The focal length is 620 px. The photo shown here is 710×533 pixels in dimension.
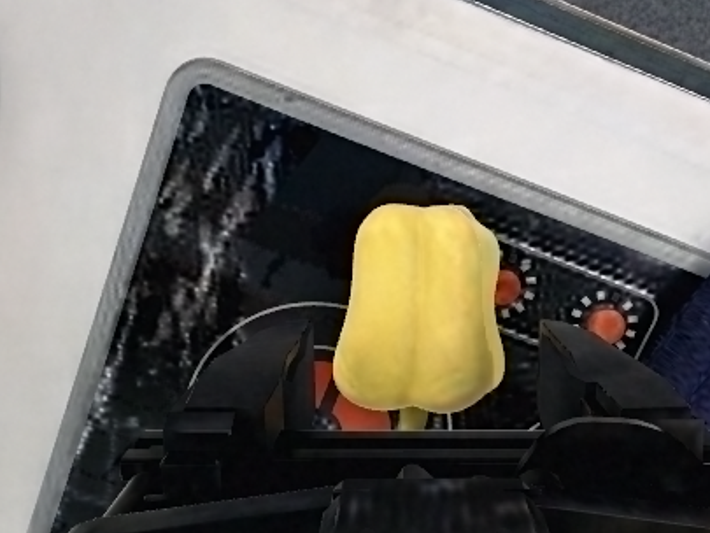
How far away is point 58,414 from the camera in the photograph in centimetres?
22.6

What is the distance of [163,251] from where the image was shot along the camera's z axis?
0.20 m

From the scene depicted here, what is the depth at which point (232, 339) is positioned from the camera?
20.9cm

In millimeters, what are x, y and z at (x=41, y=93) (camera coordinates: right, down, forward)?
(-97, -54, 199)

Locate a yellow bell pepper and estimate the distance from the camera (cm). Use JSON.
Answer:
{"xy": [421, 298], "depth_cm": 16.0}

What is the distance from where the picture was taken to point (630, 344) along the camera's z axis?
19.8 cm

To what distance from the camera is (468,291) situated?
158 millimetres

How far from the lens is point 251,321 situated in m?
0.21

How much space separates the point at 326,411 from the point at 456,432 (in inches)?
4.37

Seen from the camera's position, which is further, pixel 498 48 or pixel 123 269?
pixel 123 269

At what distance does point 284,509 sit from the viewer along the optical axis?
0.272 ft

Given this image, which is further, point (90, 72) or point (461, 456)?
point (90, 72)

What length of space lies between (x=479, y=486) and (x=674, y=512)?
0.03 meters

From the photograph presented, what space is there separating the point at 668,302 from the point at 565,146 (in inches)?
2.42

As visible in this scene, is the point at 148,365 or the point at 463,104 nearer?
the point at 463,104

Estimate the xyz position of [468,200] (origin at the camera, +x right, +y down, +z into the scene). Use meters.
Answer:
(0.036, -0.021, 0.191)

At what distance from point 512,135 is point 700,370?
0.09 metres

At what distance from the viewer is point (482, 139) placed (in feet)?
0.62
